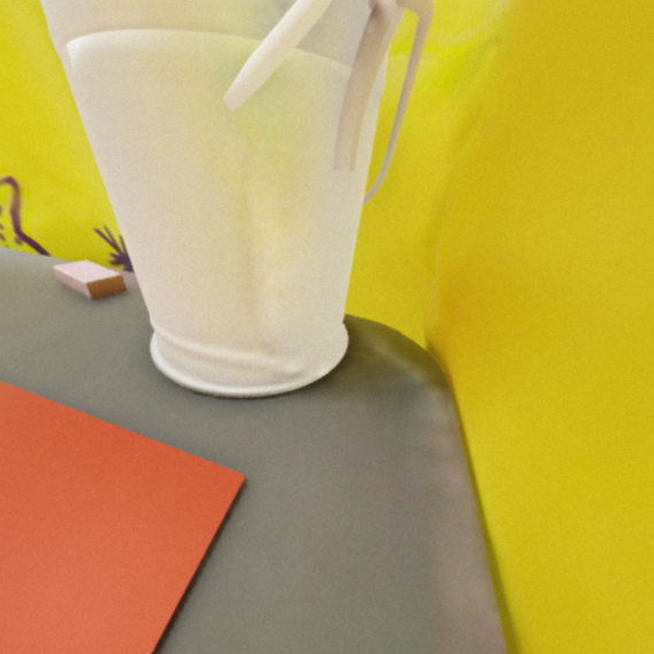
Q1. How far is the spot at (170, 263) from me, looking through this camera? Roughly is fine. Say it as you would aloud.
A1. Seven centimetres

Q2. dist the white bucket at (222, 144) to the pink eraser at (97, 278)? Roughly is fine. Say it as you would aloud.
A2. Fourteen centimetres

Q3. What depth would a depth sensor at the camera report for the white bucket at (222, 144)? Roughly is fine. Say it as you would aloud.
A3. Five centimetres

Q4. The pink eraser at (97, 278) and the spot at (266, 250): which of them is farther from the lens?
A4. The pink eraser at (97, 278)

